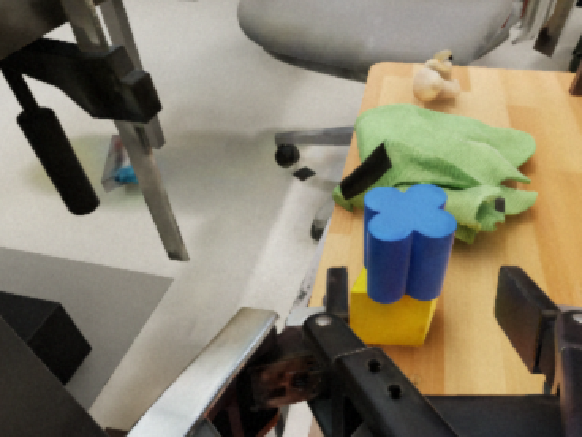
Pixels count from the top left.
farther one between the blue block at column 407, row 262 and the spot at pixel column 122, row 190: spot at pixel column 122, row 190
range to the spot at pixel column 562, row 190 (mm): 309
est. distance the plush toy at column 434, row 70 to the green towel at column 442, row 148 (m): 0.156
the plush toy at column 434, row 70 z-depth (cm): 41.7
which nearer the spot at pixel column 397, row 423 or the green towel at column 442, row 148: spot at pixel column 397, row 423
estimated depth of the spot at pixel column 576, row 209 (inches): 11.5
